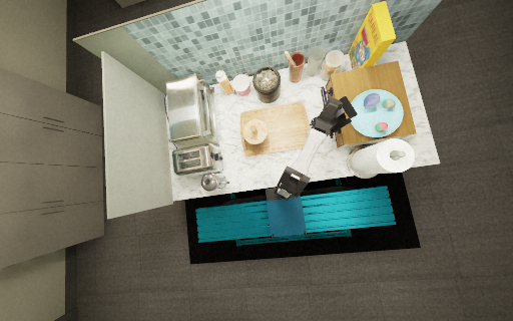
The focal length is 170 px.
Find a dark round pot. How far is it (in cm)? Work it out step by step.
Location: (267, 96)
Opposite edges: (253, 86), (280, 83)
Apparent size = √((280 − 253)² + (86 − 83)²) = 27 px
Physical size ≈ 15.3 cm
Distance = focal length × physical size ÷ apparent size = 170 × 15.3 ÷ 27 = 96.3 cm
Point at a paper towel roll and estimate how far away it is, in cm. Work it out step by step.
Location: (379, 161)
Opposite edges: (382, 141), (384, 173)
Apparent size = √((384 − 382)² + (173 − 141)²) = 32 px
Physical size ≈ 13.6 cm
Distance = focal length × physical size ÷ apparent size = 170 × 13.6 ÷ 32 = 72.2 cm
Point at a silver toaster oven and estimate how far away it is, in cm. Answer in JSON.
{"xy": [199, 128], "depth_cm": 91.7}
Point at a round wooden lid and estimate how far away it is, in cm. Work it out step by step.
Location: (259, 131)
Opposite edges: (255, 119), (255, 144)
Apparent size = 144 − 119 = 25 px
Physical size ≈ 14.3 cm
Distance = focal length × physical size ÷ apparent size = 170 × 14.3 ÷ 25 = 97.2 cm
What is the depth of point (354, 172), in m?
0.94
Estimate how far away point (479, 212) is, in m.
1.41
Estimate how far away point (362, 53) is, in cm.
88.6
